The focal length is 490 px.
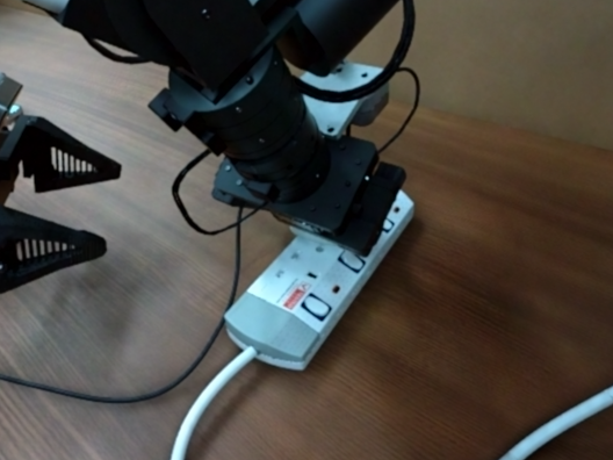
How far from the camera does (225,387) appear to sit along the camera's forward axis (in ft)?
1.123

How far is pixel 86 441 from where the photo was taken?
1.042 feet

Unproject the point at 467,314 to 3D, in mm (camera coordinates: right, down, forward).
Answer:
(122, 64, 379)

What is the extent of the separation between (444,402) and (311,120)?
20.2 centimetres

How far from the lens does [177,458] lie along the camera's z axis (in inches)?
11.65

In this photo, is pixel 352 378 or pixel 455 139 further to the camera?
pixel 455 139

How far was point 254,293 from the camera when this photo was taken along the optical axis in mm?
371

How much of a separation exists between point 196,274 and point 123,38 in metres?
0.276

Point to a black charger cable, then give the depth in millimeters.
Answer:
(144,397), 332 millimeters

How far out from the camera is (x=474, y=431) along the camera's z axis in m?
0.312

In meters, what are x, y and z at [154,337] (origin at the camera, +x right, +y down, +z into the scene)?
(-0.118, 0.084, 0.377)

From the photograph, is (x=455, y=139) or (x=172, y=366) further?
(x=455, y=139)

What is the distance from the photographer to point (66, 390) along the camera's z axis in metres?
0.342

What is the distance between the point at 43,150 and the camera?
393 millimetres

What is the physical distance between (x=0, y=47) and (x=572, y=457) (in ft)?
3.517

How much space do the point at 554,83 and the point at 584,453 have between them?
1.224 ft

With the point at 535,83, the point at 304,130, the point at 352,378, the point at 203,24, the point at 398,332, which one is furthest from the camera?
the point at 535,83

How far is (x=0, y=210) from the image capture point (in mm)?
302

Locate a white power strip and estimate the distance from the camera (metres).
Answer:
(296, 288), 0.372 metres
